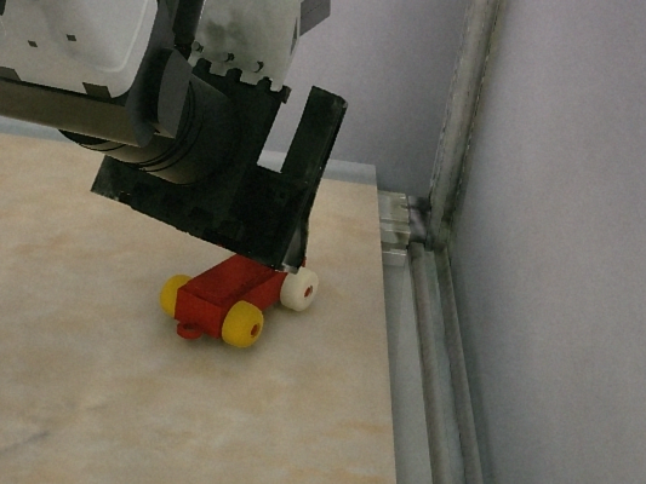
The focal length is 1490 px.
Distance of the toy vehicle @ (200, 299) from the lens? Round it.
Roughly 90 cm from the viewpoint.

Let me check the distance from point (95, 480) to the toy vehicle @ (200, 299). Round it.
Just about 16 cm.

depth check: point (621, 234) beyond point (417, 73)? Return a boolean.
False

